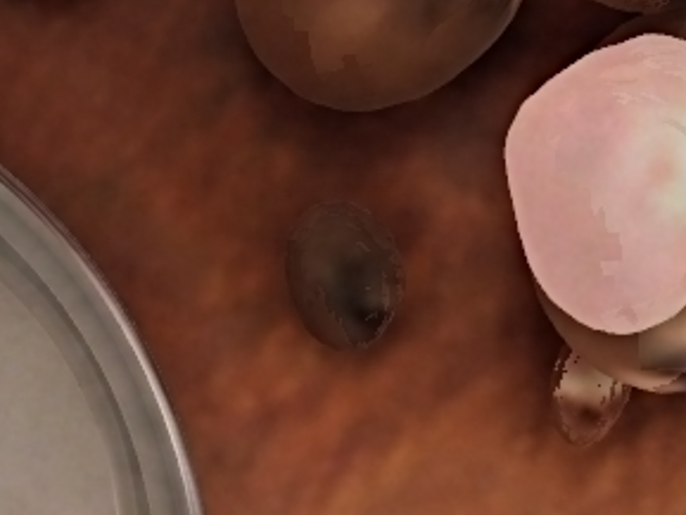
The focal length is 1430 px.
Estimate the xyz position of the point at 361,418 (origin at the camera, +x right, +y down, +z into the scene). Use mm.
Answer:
(2, 17, 148)

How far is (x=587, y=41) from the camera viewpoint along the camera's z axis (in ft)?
0.49

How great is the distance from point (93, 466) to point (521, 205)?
5.4 cm

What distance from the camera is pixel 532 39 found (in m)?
0.15

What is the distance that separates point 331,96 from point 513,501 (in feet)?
0.15

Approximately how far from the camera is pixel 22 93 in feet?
0.48

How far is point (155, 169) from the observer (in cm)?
14.7

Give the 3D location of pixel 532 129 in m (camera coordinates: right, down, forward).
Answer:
(0.014, -0.010, 0.114)

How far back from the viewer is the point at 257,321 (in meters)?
0.15

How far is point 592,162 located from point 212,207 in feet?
0.16

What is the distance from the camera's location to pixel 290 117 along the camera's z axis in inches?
5.83

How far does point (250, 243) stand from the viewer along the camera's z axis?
14.8 cm

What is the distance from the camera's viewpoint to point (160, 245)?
0.484 ft

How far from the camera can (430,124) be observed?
0.488ft

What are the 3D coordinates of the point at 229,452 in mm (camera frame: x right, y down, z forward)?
(-12, 20, 147)
